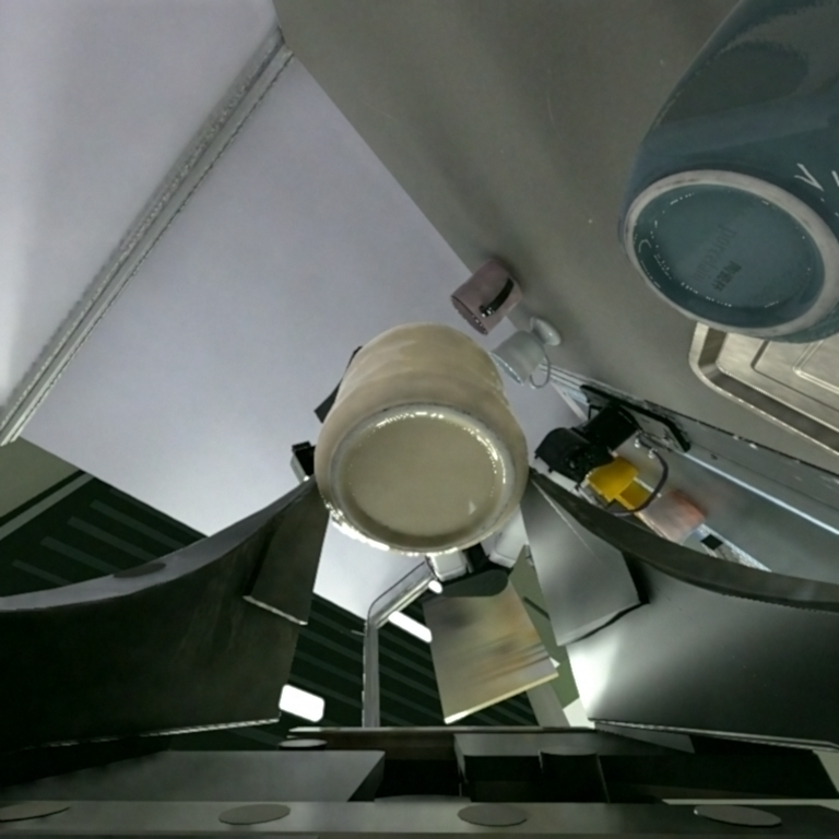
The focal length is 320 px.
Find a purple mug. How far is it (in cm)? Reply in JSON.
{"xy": [477, 298], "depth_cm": 48.8}
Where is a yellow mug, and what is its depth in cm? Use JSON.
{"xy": [604, 481], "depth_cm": 84.1}
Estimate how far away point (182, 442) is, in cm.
76.4
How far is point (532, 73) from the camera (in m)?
0.21
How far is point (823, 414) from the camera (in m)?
0.24
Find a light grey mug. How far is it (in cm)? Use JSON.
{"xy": [517, 365], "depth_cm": 53.7}
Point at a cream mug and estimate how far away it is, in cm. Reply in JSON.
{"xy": [438, 486], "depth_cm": 12.3}
